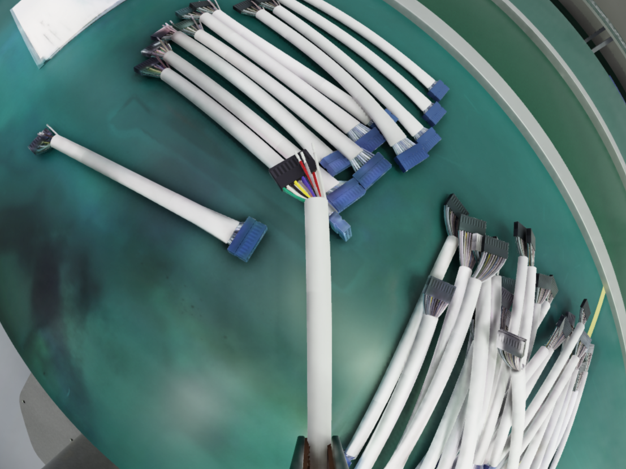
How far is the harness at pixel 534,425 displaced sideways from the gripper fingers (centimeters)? Right: 24.1 centimetres
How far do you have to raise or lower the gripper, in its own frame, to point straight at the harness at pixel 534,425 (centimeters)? Down: 6.4 centimetres
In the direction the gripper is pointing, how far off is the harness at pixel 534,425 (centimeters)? 8.7 centimetres
